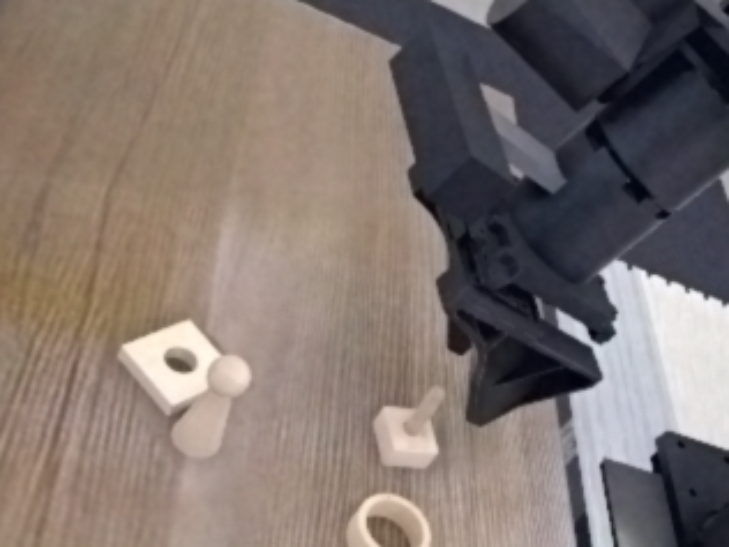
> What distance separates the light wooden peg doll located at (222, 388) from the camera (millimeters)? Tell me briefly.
The depth is 481 mm.
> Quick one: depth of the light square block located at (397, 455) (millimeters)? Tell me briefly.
553 mm from the camera.
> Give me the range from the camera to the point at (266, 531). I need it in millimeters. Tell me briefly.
The depth is 497 mm.
